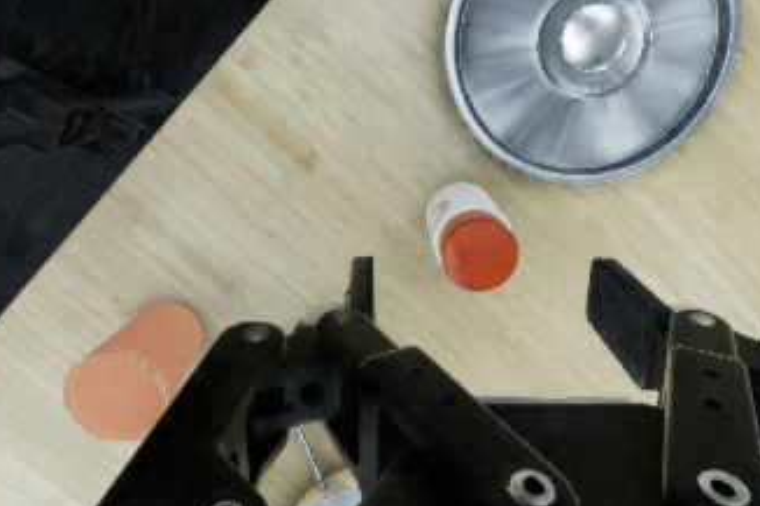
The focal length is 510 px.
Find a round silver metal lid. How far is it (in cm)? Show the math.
Pixel: (581, 59)
Edges: (443, 32), (741, 32)
Size in the image = 741 - 443 = 298 px
Physical size ~ 12.0 cm
Distance = focal length * physical size / size in the image = 510 * 12.0 / 298 = 20.5 cm
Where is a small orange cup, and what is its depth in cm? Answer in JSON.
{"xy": [113, 371], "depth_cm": 22.6}
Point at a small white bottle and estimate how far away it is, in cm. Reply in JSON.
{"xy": [451, 204], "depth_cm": 20.2}
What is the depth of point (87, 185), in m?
1.002
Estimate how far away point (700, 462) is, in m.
0.069
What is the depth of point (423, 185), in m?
0.231
